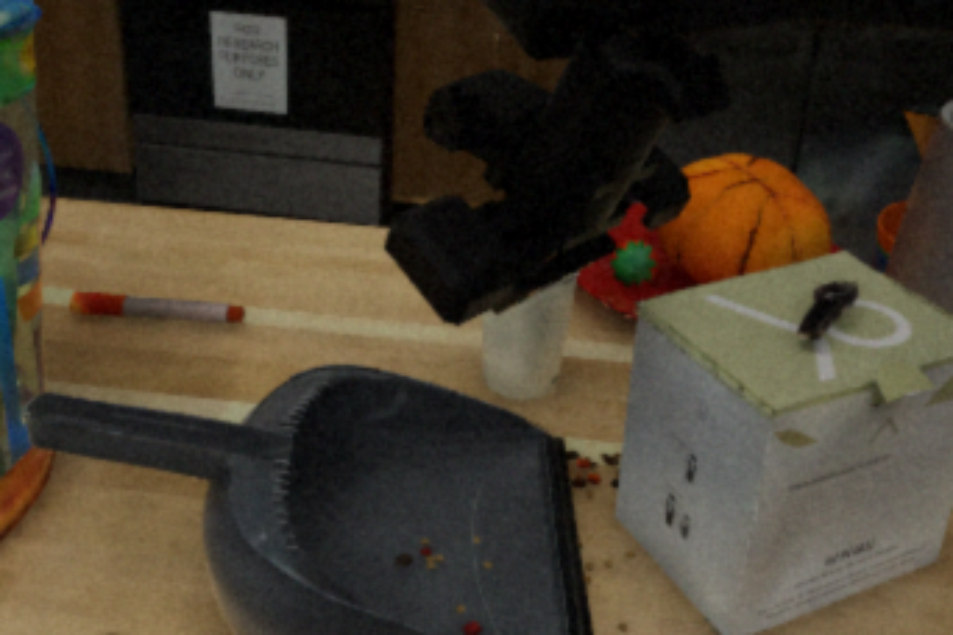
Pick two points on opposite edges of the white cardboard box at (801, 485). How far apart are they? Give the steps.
Physical size ≈ 20.8 cm
Edge pixels: (790, 620), (822, 256)
Size in pixels = √((822 − 790)² + (620 − 256)²) = 365 px
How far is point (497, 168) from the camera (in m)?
0.57
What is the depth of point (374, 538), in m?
0.64
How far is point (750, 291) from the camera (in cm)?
63.1
